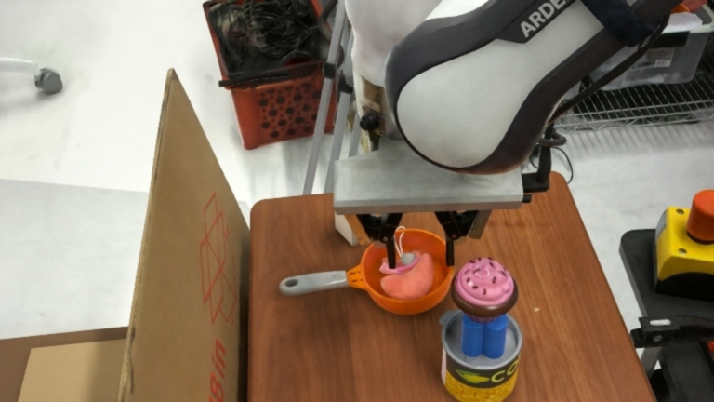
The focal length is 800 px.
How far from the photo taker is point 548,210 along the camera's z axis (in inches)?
33.30

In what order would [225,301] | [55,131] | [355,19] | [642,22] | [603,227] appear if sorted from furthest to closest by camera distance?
[55,131], [603,227], [225,301], [355,19], [642,22]

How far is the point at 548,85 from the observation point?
1.346 feet

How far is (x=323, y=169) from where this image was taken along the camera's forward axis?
204.9cm

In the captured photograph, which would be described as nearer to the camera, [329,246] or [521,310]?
[521,310]

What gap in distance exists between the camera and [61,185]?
206.0 centimetres

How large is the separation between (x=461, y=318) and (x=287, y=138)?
1497 mm

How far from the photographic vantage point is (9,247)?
1910mm

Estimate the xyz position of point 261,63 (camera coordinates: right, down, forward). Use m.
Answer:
(-0.230, -0.332, 1.943)

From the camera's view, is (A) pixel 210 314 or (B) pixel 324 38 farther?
(B) pixel 324 38

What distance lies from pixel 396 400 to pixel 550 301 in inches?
7.14

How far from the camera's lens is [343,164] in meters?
0.578

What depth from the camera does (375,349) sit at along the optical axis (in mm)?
730

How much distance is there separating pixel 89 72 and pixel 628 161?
5.156 ft

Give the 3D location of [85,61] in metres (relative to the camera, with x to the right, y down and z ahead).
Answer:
(-0.834, -0.428, 2.471)

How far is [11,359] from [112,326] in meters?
0.839

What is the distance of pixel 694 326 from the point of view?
0.733 metres
